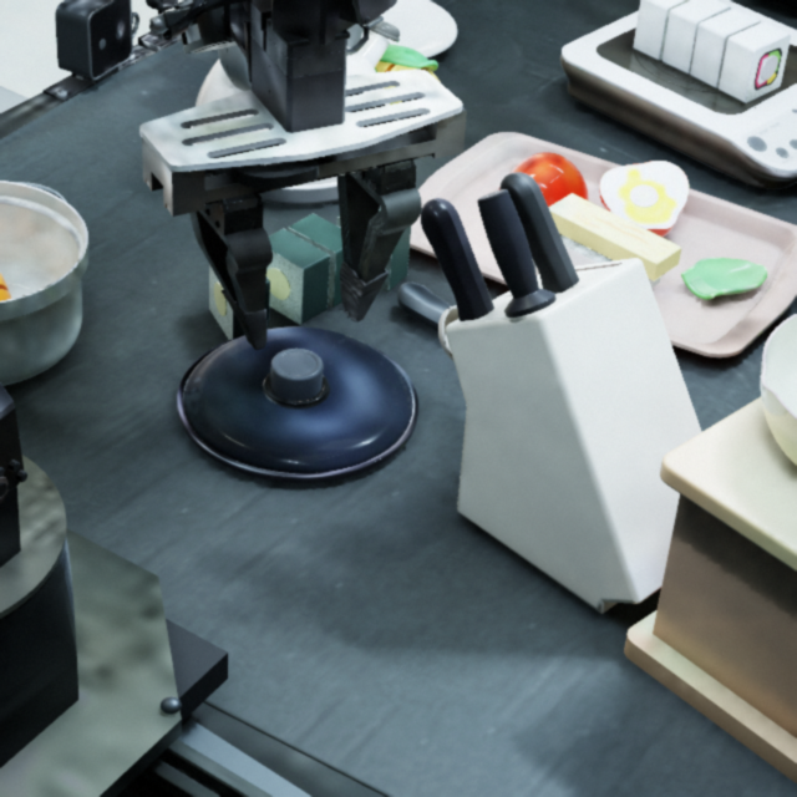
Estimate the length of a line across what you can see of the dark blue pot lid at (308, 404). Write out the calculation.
Real span ≈ 12.2 cm
Endpoints: (176, 404), (418, 404)
Span in the image = 418 - 176 = 242 px
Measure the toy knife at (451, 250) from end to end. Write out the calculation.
Real span ≈ 5.7 cm
Endpoints: (431, 199), (479, 318)
Span in the image = √((479 - 431)² + (318 - 199)²) = 128 px
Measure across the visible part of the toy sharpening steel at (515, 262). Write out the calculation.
Real span ≈ 5.4 cm
Endpoints: (492, 191), (532, 312)
Span in the image = √((532 - 492)² + (312 - 191)²) = 127 px
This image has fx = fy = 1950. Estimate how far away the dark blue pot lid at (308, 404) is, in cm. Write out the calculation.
Depth = focal length · real span / span in the image = 1950 · 12.2 / 242 = 98.3 cm
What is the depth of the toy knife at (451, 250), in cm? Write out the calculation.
Depth = focal length · real span / span in the image = 1950 · 5.7 / 128 = 86.8 cm
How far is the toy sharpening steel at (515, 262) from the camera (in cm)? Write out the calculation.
Depth = focal length · real span / span in the image = 1950 · 5.4 / 127 = 82.9 cm
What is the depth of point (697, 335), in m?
1.063
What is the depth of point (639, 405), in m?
0.867
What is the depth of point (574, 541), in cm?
87.4
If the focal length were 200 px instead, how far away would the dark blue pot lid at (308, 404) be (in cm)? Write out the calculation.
Depth = focal length · real span / span in the image = 200 · 12.2 / 242 = 10.1 cm
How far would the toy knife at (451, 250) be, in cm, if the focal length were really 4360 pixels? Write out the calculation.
Depth = focal length · real span / span in the image = 4360 · 5.7 / 128 = 194.2 cm
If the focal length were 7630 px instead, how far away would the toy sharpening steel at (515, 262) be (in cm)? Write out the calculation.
Depth = focal length · real span / span in the image = 7630 · 5.4 / 127 = 324.4 cm
